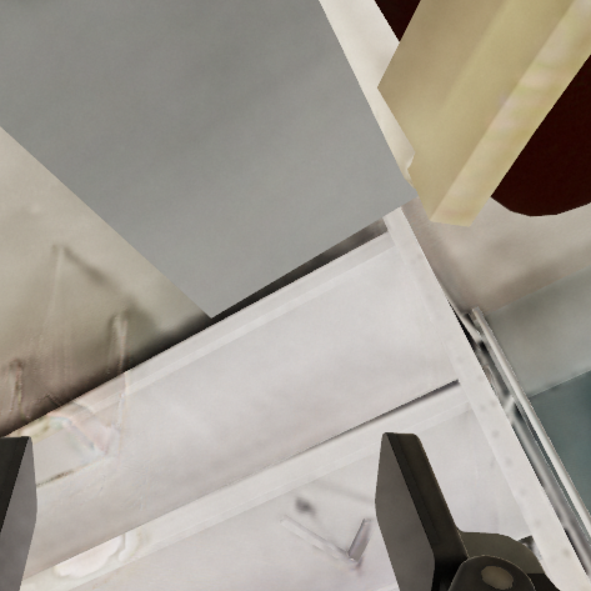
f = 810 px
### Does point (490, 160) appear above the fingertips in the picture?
yes

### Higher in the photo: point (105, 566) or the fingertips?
the fingertips

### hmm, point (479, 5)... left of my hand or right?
right

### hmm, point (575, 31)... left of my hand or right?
right

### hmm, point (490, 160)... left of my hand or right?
right

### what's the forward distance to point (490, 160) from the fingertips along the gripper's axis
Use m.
0.076

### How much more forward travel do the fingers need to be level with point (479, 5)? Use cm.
9.9

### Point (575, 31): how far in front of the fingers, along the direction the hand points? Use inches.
2.4

